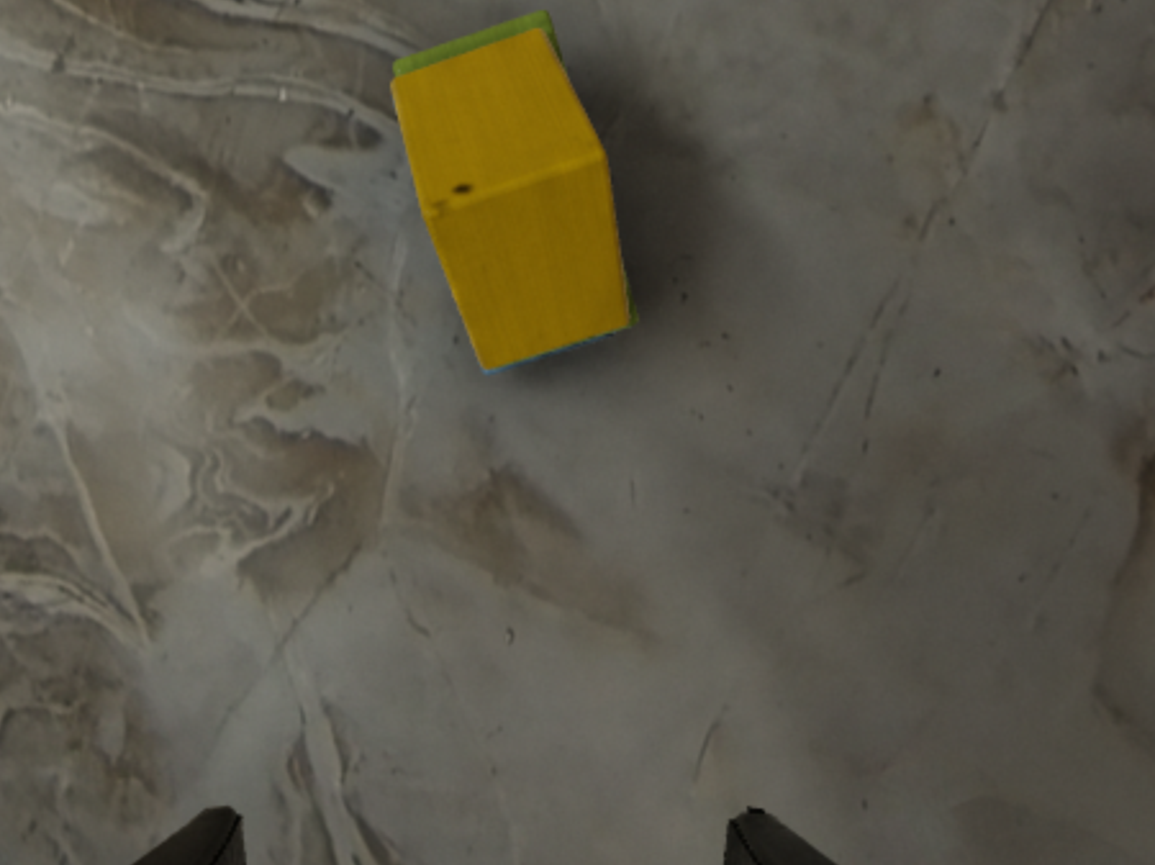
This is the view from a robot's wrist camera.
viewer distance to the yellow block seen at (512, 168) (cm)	12
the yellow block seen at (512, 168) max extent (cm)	5
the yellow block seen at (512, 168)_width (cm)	3
